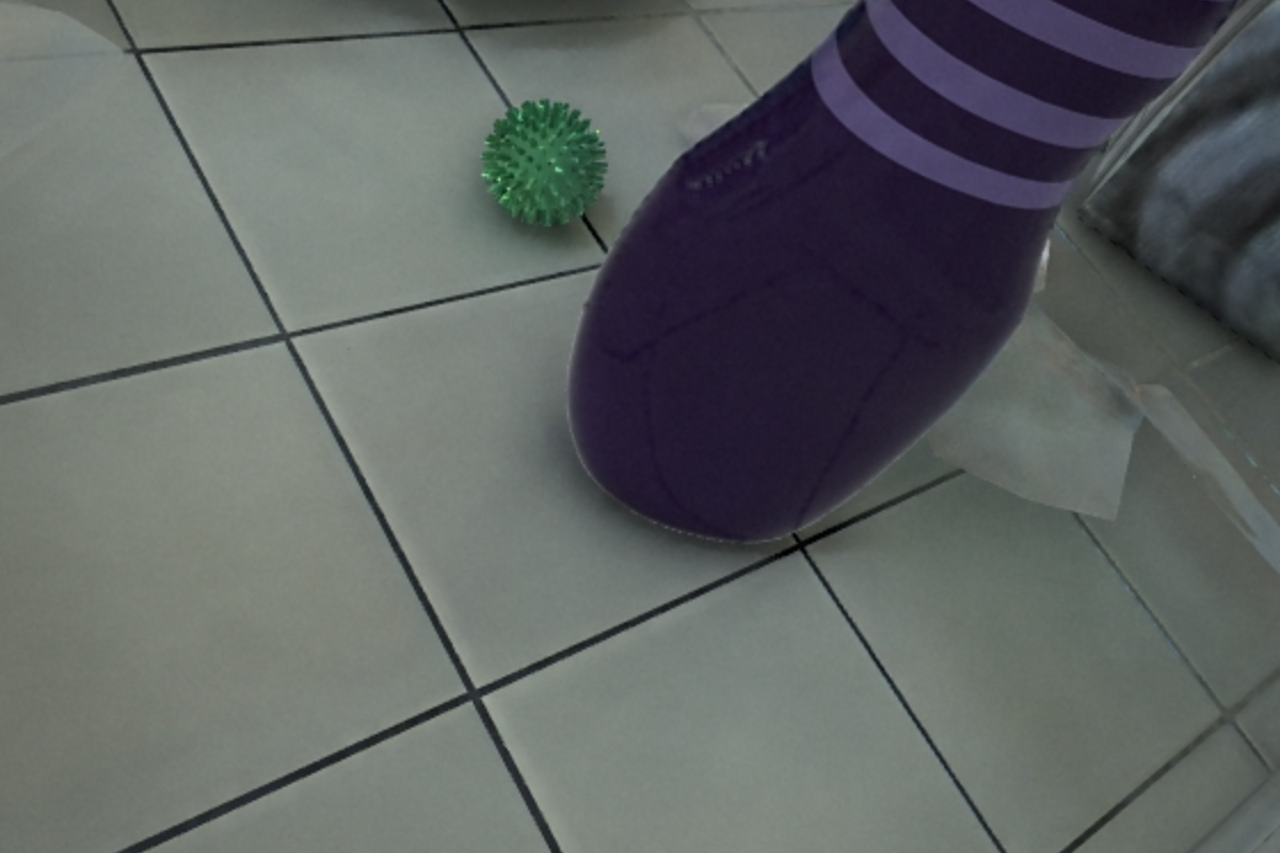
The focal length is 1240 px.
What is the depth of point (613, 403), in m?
0.32
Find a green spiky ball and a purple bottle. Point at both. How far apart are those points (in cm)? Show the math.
Green spiky ball: at (563, 163), depth ≈ 38.2 cm
Purple bottle: at (744, 287), depth ≈ 28.3 cm
Gap across the image ≈ 7.0 cm
Depth gap = 38.2 - 28.3 = 9.9 cm
Total distance = √(gap across the image² + depth gap²) = √(7.0² + 9.9²) = 12.1 cm
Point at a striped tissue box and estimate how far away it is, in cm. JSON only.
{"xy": [1246, 220], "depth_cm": 51.2}
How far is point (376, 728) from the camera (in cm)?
28.5
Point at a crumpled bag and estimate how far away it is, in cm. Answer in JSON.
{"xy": [1070, 405], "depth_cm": 39.6}
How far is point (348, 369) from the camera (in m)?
0.34
